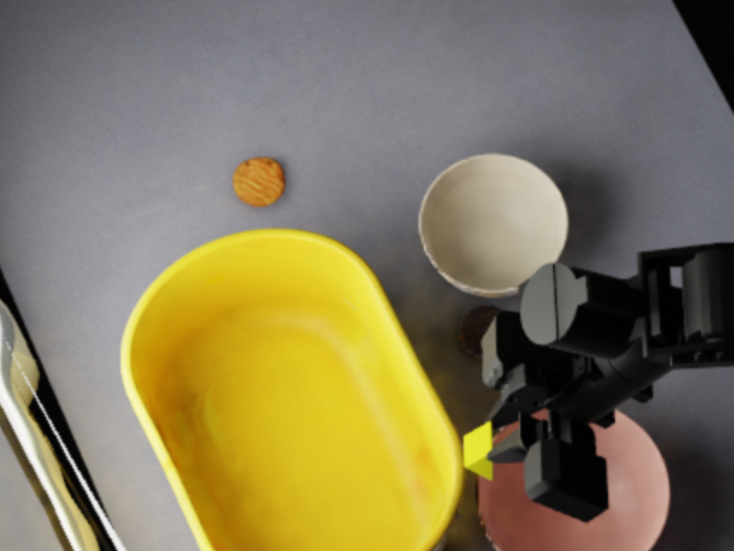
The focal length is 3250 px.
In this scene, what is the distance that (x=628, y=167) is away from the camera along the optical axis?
8.717 ft

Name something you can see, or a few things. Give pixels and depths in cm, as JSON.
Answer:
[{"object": "yellow triangular block", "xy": [474, 460], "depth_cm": 237.8}, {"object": "golden-brown cookie", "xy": [252, 186], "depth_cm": 265.3}, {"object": "large yellow container", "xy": [314, 390], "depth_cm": 259.6}, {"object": "white bowl", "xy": [512, 224], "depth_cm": 263.5}]

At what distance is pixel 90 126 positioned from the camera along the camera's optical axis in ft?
8.81

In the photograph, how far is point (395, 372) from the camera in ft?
8.35

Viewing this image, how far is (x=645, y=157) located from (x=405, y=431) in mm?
309

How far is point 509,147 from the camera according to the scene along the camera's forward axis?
8.749 ft

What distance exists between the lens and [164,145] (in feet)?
8.78

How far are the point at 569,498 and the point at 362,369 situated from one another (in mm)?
370

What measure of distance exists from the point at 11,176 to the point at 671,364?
0.70m

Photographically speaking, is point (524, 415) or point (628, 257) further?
point (628, 257)

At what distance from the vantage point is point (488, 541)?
255.1cm

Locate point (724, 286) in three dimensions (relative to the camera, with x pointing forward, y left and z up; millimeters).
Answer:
(2185, -240, -8)

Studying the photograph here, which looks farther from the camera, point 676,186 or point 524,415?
point 676,186

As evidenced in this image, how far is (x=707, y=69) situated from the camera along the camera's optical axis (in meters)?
2.69

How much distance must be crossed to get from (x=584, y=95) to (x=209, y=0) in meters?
0.32

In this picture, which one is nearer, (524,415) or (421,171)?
(524,415)

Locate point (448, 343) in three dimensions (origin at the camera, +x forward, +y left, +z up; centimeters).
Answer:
(260.9, -6.6, -5.5)

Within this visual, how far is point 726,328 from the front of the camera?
85.62 inches
